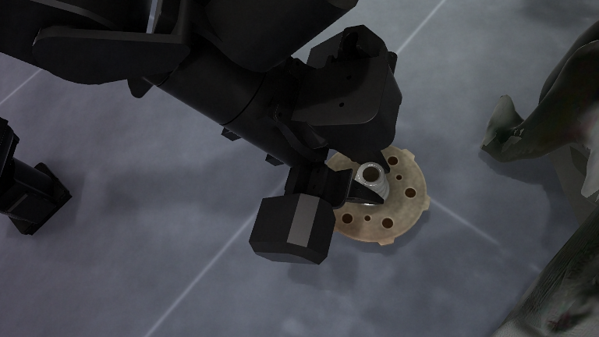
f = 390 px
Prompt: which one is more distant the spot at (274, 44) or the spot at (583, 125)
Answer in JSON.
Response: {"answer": "spot at (583, 125)"}

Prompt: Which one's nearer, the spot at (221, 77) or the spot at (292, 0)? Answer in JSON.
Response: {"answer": "spot at (292, 0)"}

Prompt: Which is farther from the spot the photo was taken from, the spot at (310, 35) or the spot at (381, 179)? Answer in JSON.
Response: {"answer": "spot at (381, 179)"}

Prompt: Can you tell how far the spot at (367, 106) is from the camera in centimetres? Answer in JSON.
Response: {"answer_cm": 22.2}

